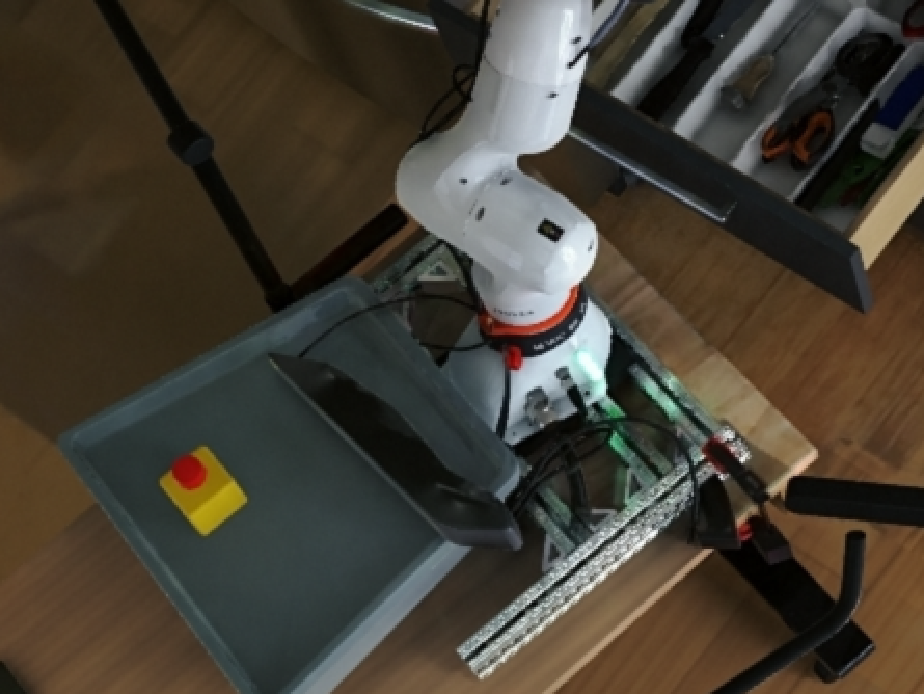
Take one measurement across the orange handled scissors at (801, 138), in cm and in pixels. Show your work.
Real span ≈ 9.2 cm
Endpoints: (764, 154), (834, 125)
Span in the image = √((834 - 764)² + (154 - 125)²) = 76 px
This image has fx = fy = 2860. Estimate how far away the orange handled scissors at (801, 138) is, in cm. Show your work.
Distance from the camera = focal length · real span / span in the image = 2860 · 9.2 / 76 = 346.2 cm
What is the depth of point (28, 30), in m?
4.911
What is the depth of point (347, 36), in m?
4.393
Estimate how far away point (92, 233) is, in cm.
471.8
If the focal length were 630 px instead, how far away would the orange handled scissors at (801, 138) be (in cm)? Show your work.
Distance from the camera = focal length · real span / span in the image = 630 · 9.2 / 76 = 76.3 cm
